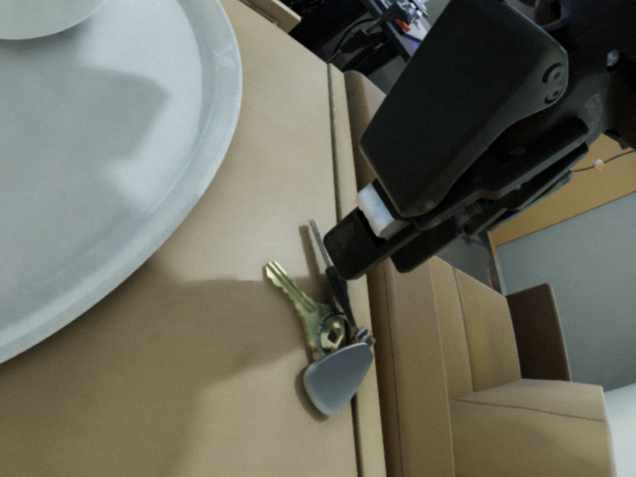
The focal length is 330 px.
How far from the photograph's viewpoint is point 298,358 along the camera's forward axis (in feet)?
0.45

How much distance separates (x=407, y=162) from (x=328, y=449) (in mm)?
125

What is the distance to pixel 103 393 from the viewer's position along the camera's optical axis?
78 millimetres

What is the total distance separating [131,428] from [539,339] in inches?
71.86

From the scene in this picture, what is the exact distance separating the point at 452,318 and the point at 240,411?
93.1 cm

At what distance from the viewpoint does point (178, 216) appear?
99 mm

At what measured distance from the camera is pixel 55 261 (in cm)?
7.8

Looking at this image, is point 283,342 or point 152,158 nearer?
point 152,158

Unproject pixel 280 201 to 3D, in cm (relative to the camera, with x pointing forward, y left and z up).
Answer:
(16.7, 1.9, 1.9)

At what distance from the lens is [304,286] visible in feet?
0.51

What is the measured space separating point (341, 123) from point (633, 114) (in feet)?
0.65

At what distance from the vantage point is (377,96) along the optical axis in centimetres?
43.4

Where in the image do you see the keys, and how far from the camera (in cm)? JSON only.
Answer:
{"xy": [327, 380], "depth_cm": 13.5}

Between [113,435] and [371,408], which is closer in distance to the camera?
[113,435]

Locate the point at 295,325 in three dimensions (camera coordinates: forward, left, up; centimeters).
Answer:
(14.4, 1.0, -3.9)

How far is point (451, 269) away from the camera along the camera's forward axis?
107.6 centimetres

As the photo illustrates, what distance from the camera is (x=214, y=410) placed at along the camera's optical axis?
0.334 feet
